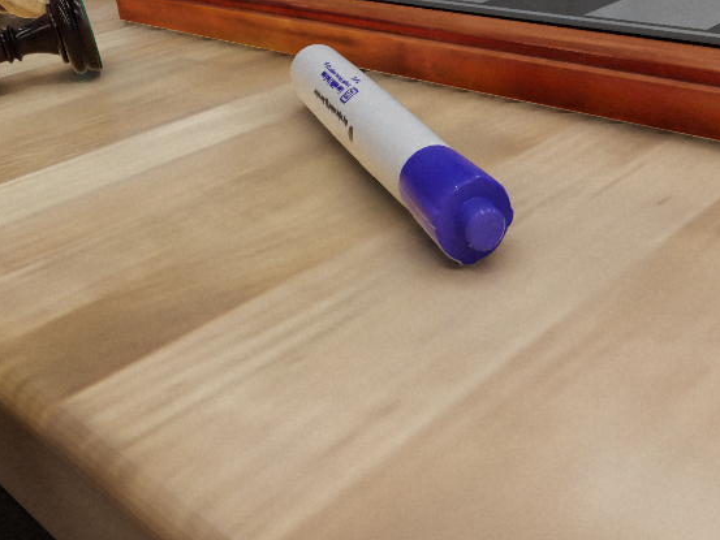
What is the Euclidean distance between the white marker @ (x=353, y=117) and point (x=710, y=279)? About 94 millimeters.
Judge whether the white marker @ (x=353, y=117) lies more than 300 millimeters away from the camera. True or false? False.
Depth ordering question: point (x=438, y=359) in front of point (x=598, y=82) relative to the camera? True or false? True.
How far off is point (x=529, y=253) from whoever took this picture? About 177 millimeters.
Next: depth of point (x=710, y=279) minus depth of point (x=202, y=504). About 40 millimeters.
Depth reading at point (x=65, y=420)? About 143 millimeters.
